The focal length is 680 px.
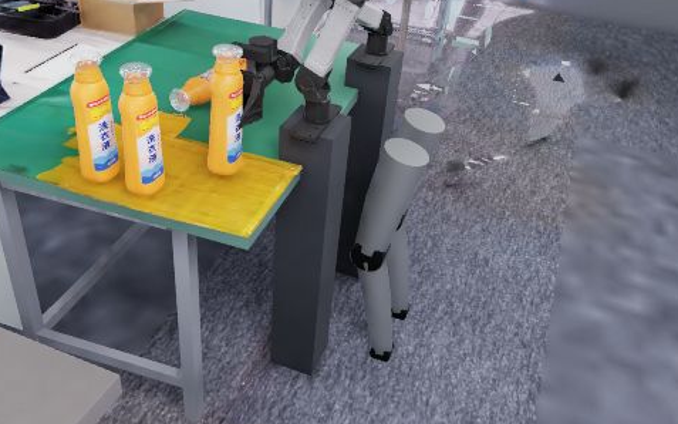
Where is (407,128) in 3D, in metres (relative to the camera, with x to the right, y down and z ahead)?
(0.192, -0.234, 1.908)

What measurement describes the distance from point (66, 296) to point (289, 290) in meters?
0.703

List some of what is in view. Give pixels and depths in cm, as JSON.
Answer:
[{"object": "cardboard box", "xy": [115, 16], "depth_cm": 227.9}, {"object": "black tool case", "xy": [24, 19], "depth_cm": 219.9}, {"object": "orange bottle", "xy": [219, 141], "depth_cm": 151.7}]

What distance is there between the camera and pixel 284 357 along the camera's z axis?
209.2cm

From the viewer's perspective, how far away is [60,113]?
1804 mm

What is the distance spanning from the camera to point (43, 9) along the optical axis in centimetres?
233.2

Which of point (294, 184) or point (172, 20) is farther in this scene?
point (172, 20)

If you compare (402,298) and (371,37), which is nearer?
(371,37)

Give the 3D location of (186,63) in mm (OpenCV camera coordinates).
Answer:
(-482, -471, 2138)

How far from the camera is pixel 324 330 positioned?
210.4 cm

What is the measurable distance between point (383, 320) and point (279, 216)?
0.514 metres

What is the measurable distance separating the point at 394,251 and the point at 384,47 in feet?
2.088

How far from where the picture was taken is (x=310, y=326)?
77.93 inches

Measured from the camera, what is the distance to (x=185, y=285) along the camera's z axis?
1.631 metres

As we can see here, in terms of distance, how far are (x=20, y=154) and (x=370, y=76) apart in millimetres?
999

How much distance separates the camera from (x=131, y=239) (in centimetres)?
233.5

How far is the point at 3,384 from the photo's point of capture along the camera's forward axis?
40.46 inches

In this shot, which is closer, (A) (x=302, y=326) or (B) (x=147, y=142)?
(B) (x=147, y=142)
